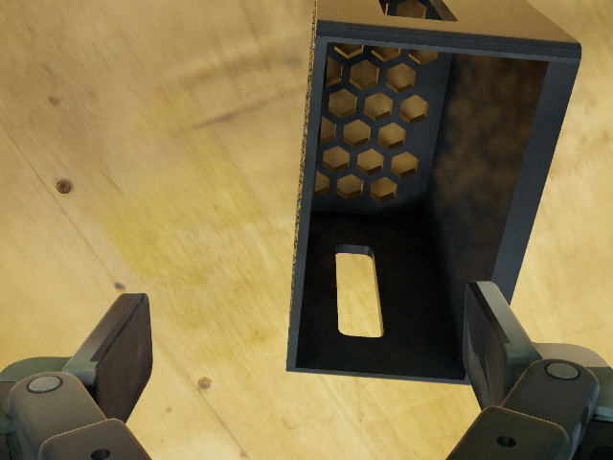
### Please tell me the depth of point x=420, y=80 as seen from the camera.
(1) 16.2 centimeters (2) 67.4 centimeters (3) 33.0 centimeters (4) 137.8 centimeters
3

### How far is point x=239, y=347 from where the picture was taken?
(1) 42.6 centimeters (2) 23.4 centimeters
1

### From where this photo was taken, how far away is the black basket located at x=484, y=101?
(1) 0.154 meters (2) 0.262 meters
2

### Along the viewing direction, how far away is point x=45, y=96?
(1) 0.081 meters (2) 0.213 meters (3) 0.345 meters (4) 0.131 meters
3

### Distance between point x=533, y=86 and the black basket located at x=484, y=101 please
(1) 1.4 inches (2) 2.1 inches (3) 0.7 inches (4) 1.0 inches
2

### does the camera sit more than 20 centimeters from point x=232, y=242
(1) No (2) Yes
2

